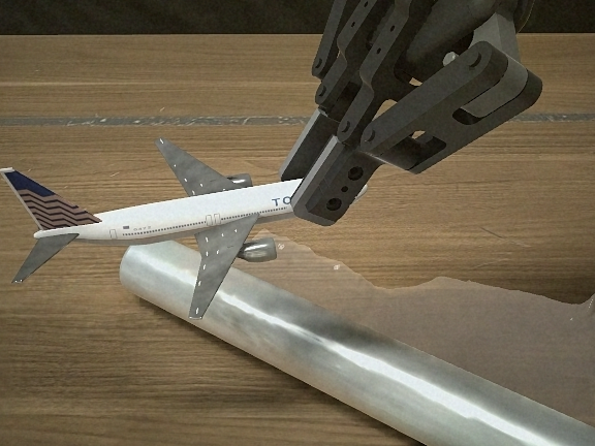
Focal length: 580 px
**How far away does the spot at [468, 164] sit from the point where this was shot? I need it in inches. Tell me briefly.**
It's 20.9 inches away.

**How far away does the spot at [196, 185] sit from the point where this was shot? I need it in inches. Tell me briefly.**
It's 10.6 inches away.

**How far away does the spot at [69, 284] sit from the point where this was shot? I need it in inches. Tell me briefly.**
It's 16.7 inches away.

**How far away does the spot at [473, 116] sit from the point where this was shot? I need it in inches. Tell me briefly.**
It's 7.3 inches away.

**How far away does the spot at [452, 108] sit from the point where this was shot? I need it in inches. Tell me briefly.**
It's 7.0 inches away.

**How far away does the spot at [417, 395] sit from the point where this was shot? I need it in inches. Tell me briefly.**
It's 11.3 inches away.

